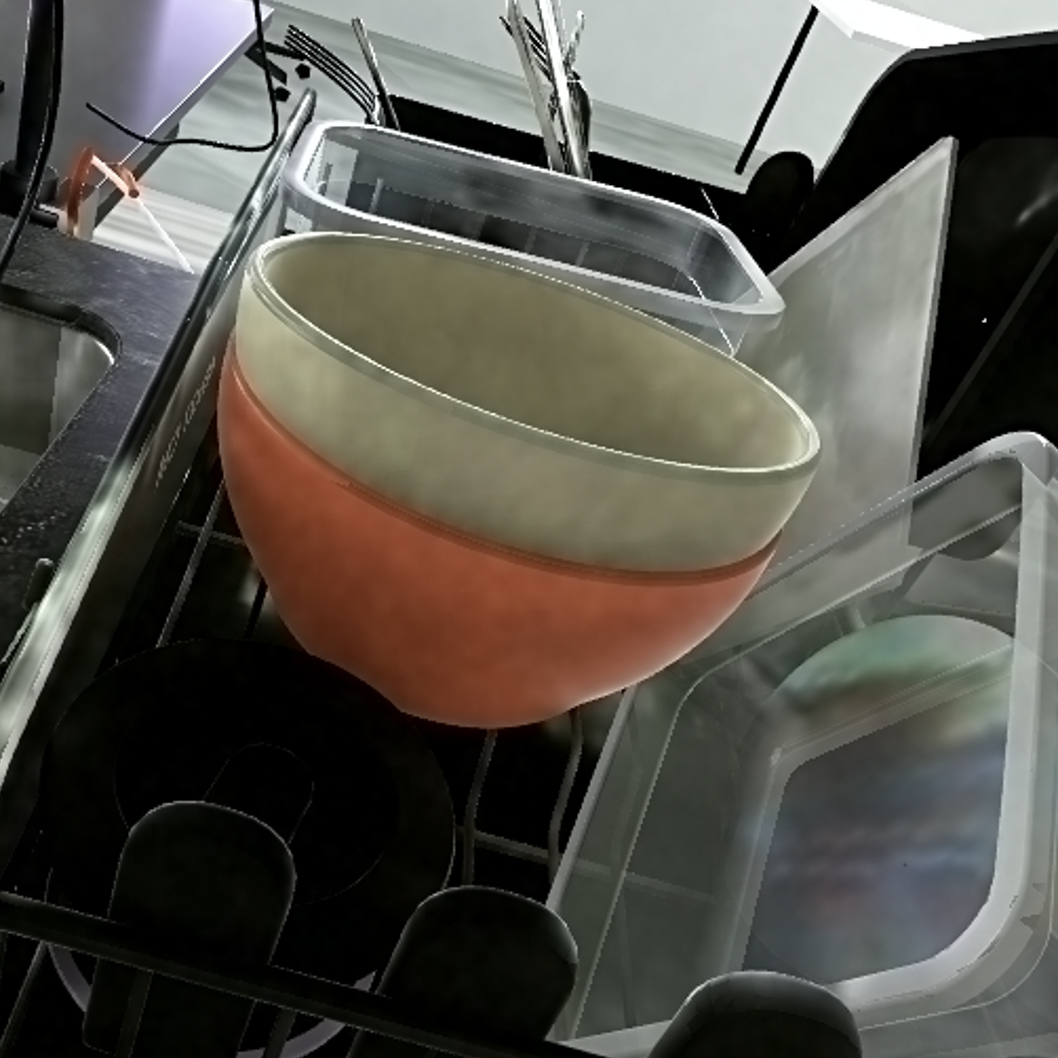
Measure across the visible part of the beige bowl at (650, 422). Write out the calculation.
True size: about 13.4 cm
Edge pixels: (236, 314), (798, 501)
Size in pixels = sqrt((798 - 236)^2 + (501 - 314)^2) = 592 px
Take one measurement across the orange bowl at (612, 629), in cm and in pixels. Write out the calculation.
True size: about 11.7 cm
Edge pixels: (225, 484), (686, 653)
Size in pixels = sqrt((686 - 225)^2 + (653 - 484)^2) = 491 px
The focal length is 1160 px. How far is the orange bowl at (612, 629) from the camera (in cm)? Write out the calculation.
Depth = focal length * true size / size in pixels = 1160 * 11.7 / 491 = 27.6 cm
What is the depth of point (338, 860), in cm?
24.4
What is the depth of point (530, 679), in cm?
26.7
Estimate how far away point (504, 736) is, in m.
0.417
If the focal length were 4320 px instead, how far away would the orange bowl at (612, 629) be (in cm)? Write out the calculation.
Depth = focal length * true size / size in pixels = 4320 * 11.7 / 491 = 102.9 cm
